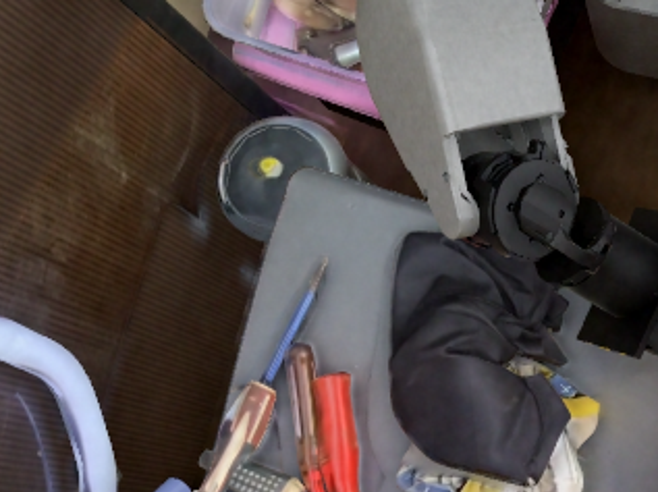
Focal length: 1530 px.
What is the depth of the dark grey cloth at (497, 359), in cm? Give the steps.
Actual span ≈ 13.1 cm
Endpoints: (388, 359), (566, 359)
Span in pixels = 566 − 388 = 178 px
Distance = focal length × actual span ÷ span in pixels = 1530 × 13.1 ÷ 178 = 112.6 cm
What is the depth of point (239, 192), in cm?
142.5
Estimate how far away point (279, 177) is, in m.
1.421
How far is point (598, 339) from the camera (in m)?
1.045
